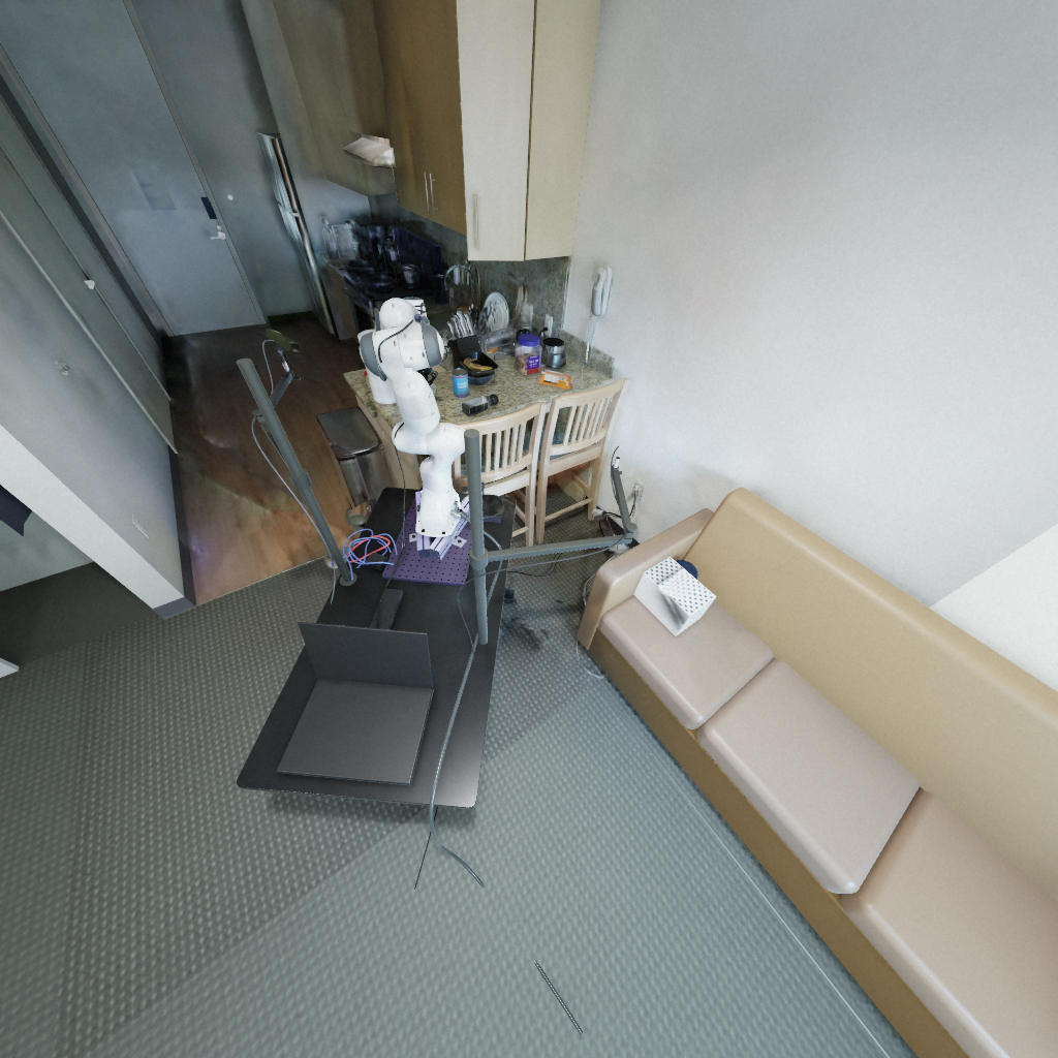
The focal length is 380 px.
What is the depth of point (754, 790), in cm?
126.3
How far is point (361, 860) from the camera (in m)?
1.418
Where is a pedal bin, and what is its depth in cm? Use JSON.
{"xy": [349, 425], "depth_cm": 219.1}
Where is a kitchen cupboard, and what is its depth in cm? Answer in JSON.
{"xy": [494, 99], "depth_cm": 148.9}
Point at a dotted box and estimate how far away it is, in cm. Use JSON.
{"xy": [684, 596], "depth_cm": 153.6}
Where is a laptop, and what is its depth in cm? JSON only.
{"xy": [371, 729], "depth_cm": 103.5}
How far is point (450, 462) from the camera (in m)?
1.351
